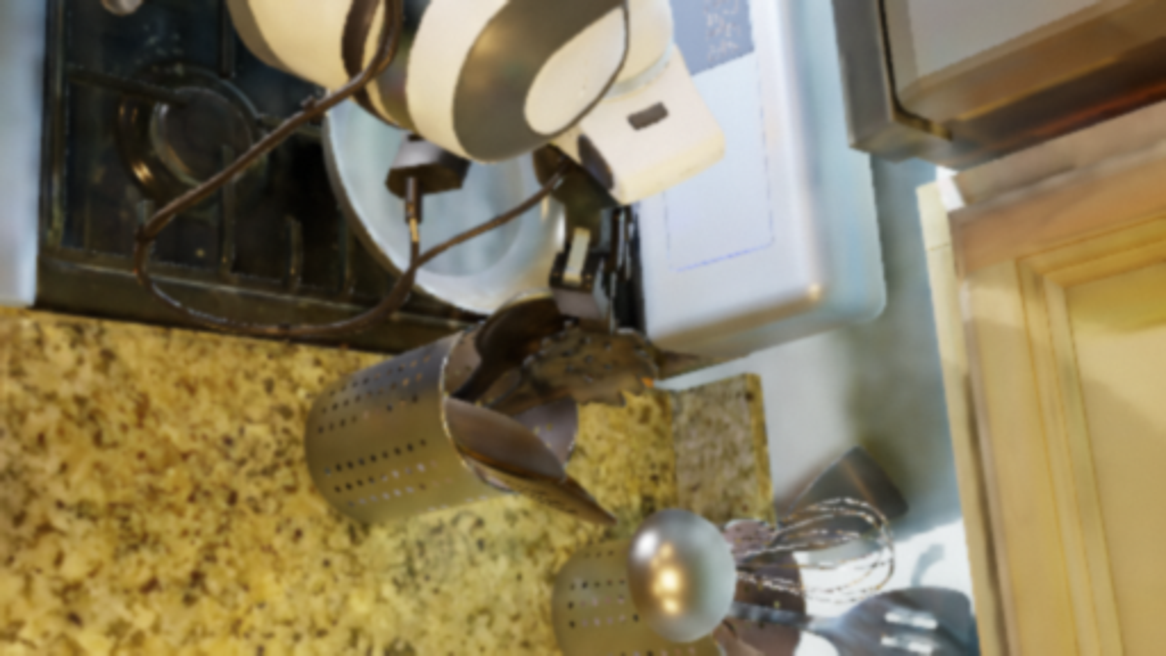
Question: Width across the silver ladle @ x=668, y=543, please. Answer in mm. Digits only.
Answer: 78

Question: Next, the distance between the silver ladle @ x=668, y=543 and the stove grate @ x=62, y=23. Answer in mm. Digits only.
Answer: 547

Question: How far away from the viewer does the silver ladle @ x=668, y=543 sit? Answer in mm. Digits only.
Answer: 892

